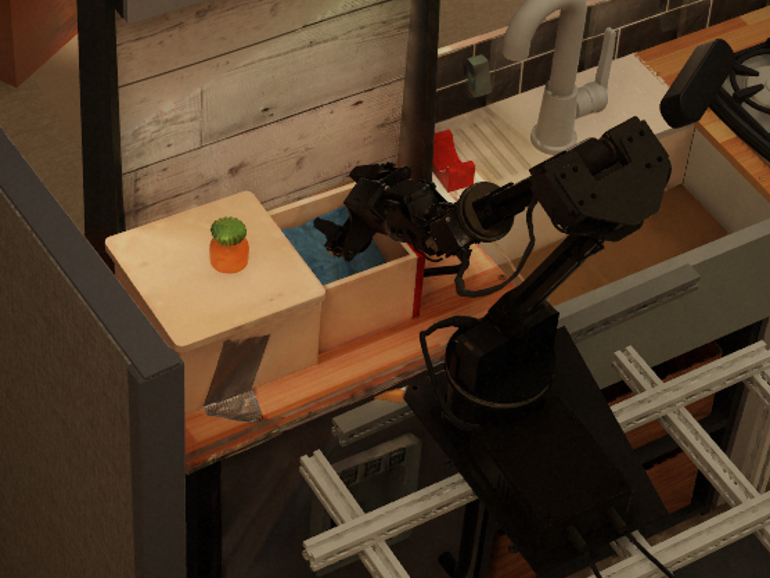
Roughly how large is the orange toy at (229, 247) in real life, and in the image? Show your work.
True size ≈ 5.3 cm
Edges: (229, 217), (229, 274)
Size in pixels = 274 - 217 = 57 px
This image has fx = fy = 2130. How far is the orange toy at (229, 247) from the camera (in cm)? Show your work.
Distance from the camera = focal length * true size / size in pixels = 2130 * 5.3 / 57 = 198.1 cm
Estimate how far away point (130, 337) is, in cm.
162.3
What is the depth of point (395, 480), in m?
2.159
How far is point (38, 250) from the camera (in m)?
1.699
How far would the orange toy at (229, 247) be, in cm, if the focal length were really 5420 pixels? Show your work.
Distance from the camera = focal length * true size / size in pixels = 5420 * 5.3 / 57 = 504.0 cm
